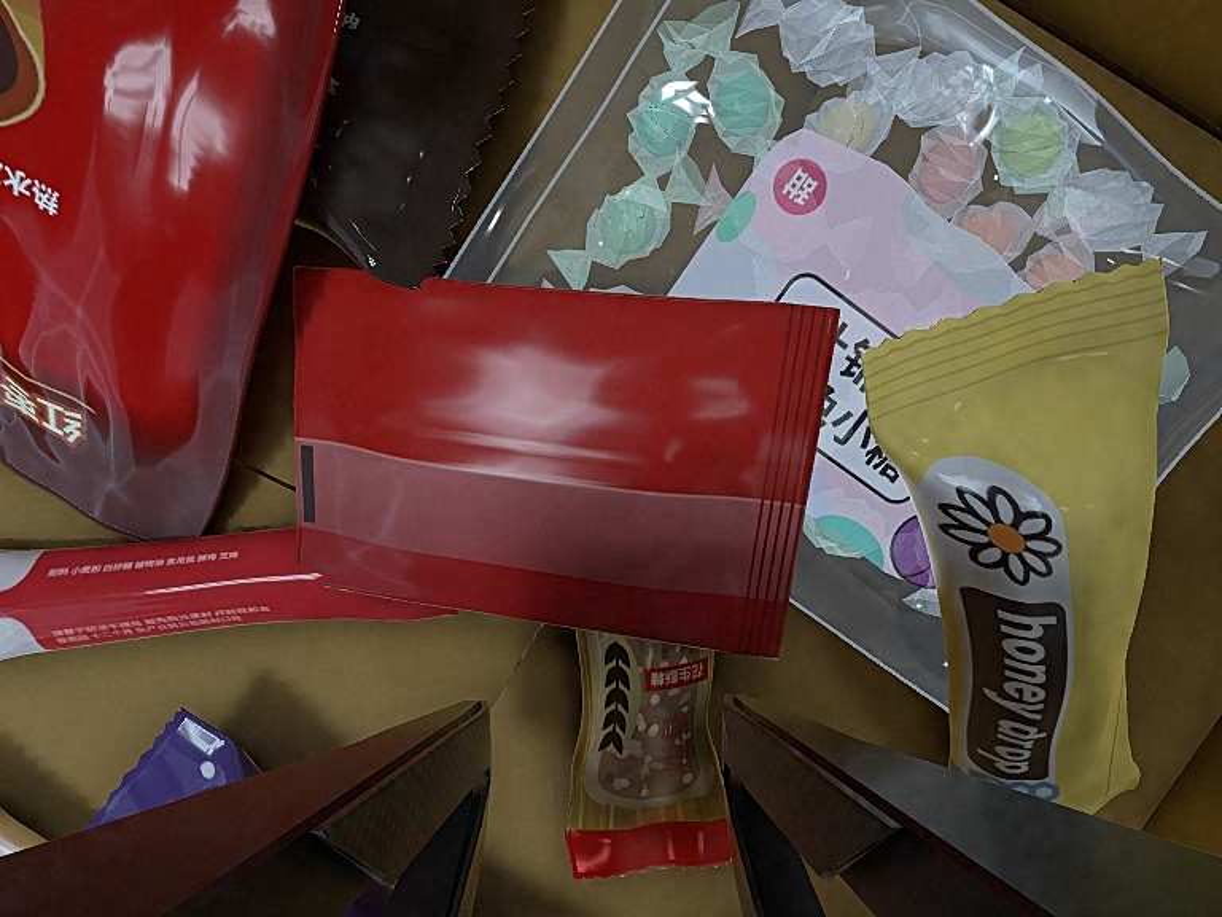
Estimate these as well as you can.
Checking: how far is the red ended gold packet at (659, 702) from the red stick sachet at (150, 600)? Use centimeters.
Answer:
9
I'm curious how wide the red flat packet at (430, 419) is. Use centimeters.
Answer:
5
Please report the distance between the lens and the red flat packet at (430, 419). Use centimeters.
Answer:
9
Work out how long the red flat packet at (430, 419) is. Use centimeters.
Answer:
8
Tell me: the red stick sachet at (150, 600) or the yellow candy pack at (1031, 674), which is nearer the camera?
Answer:
yellow candy pack
